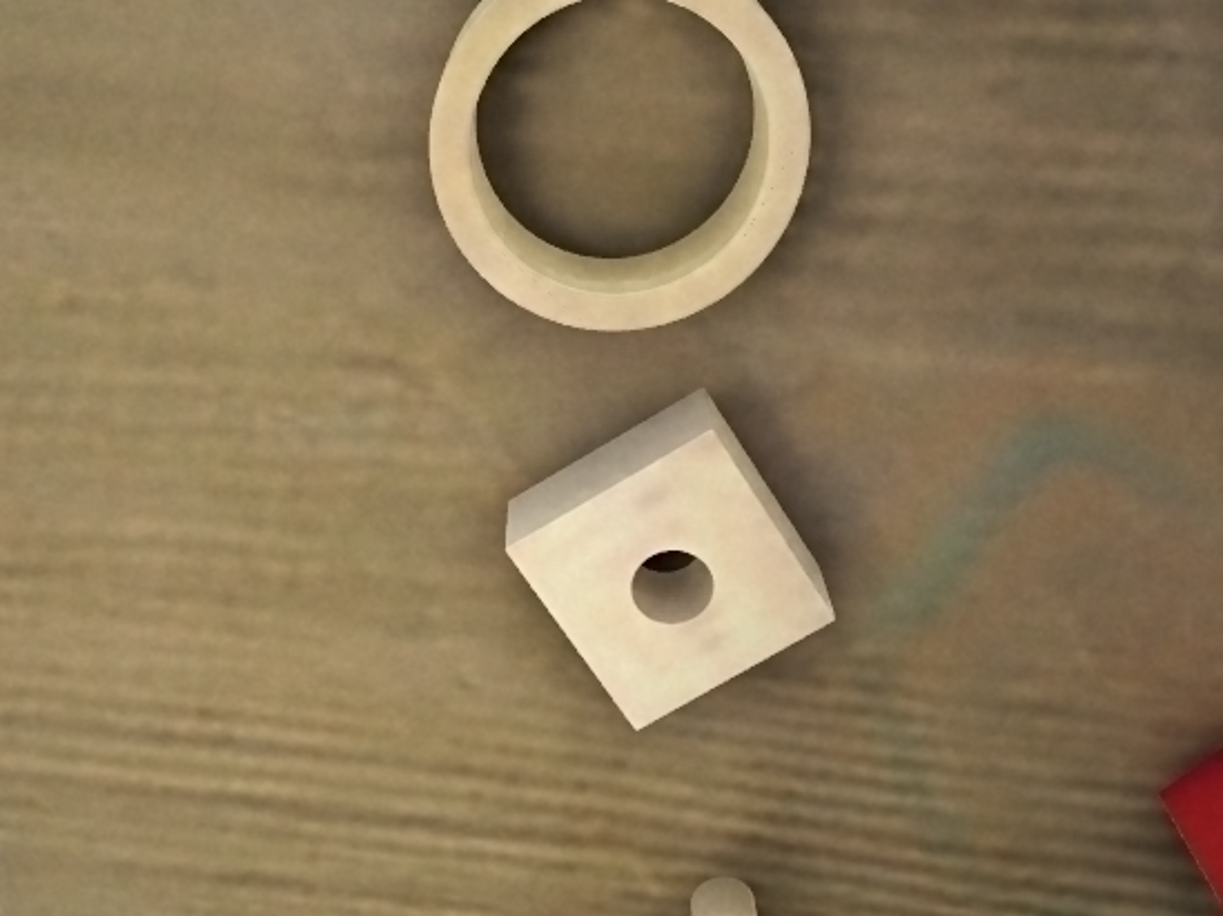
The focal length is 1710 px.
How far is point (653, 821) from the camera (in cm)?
23.4
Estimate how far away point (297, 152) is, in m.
0.20
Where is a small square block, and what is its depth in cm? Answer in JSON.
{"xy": [584, 549], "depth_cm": 20.1}
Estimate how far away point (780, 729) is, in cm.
22.8
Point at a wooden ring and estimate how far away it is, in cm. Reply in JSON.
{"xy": [468, 190], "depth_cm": 18.3}
